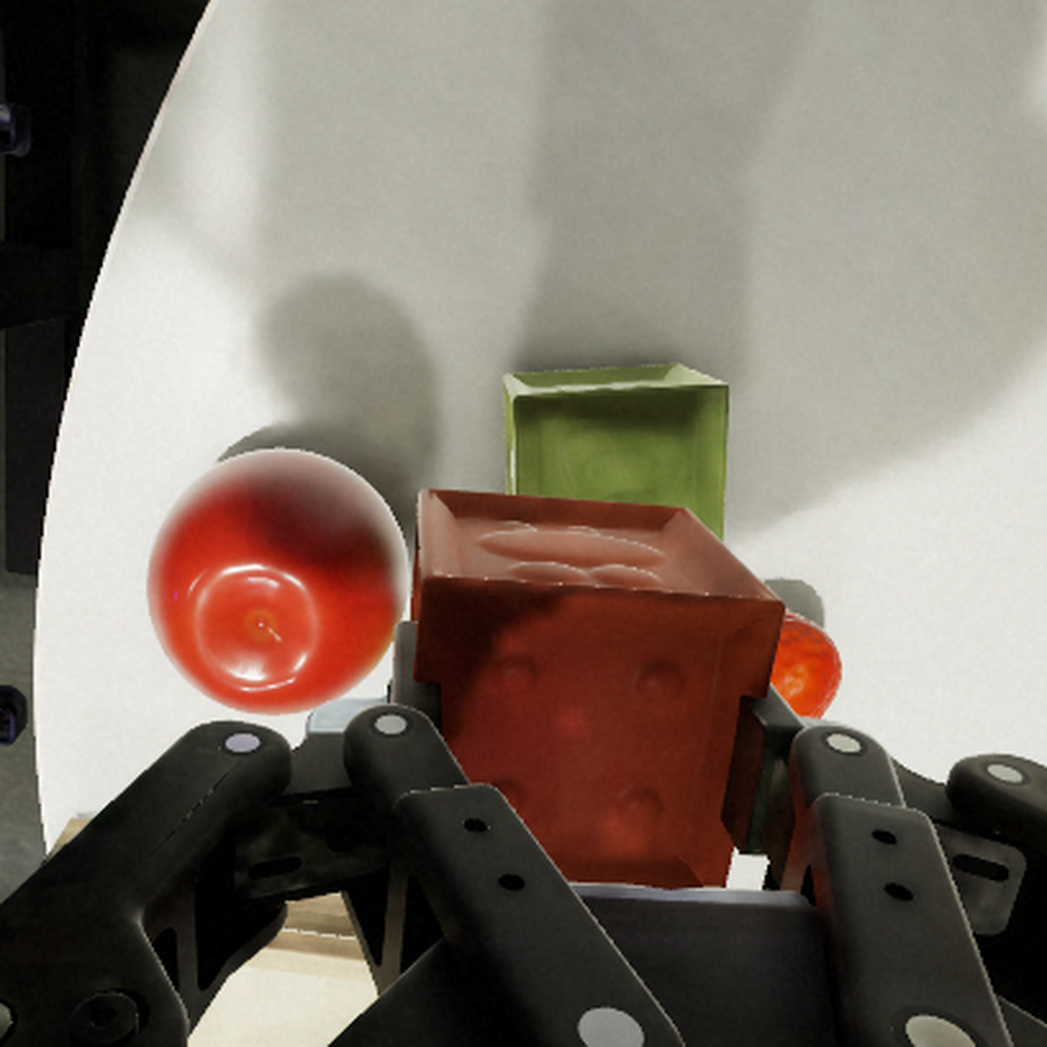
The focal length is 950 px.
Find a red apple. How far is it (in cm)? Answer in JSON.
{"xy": [275, 570], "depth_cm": 23.7}
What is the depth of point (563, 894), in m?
0.086
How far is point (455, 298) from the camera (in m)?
0.282
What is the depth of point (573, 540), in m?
0.167
